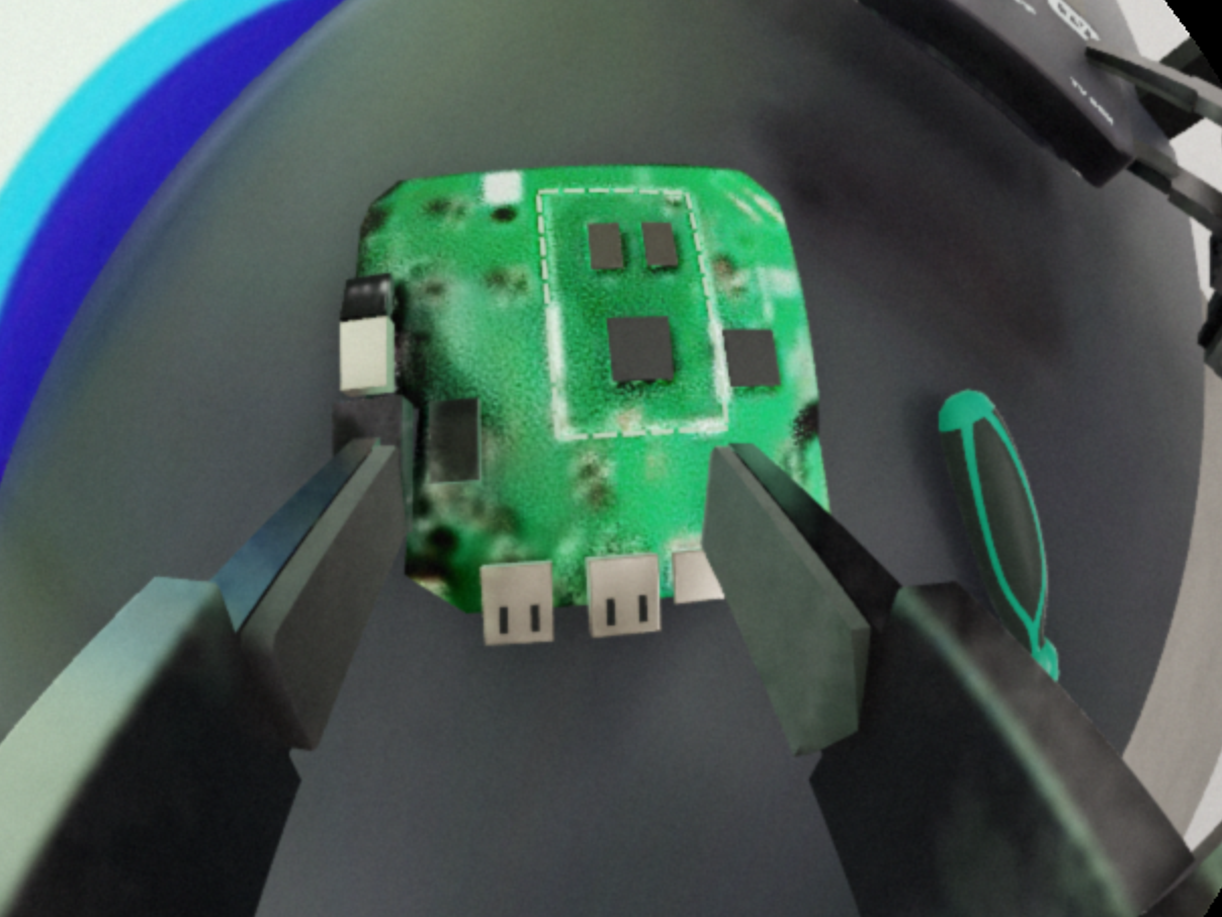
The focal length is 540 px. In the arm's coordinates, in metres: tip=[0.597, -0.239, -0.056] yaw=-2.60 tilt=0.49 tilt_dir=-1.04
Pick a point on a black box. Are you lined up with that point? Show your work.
Black box: pixel (919, 11)
Where the gripper would land: (549, 498)
Gap right in the picture ≈ 0.103 m
Gap up in the picture ≈ 0.136 m
Picture right, in the arm's axes = (cos(yaw), sin(yaw)) = (cos(-2.60), sin(-2.60)) = (-0.857, -0.516)
Picture up, in the arm's axes = (-sin(yaw), cos(yaw)) = (0.516, -0.857)
Move = gap right · picture right + gap up · picture up = 0.103 · (-0.857, -0.516) + 0.136 · (0.516, -0.857) = (-0.018, -0.170) m
Goal = tip + move = (0.597, -0.239) + (-0.018, -0.170) = (0.579, -0.409) m
Distance to move = √((-0.018)² + (-0.170)²) = 0.171 m
Lined up (within 0.02 m)? 0.171 ≥ 0.02, so no
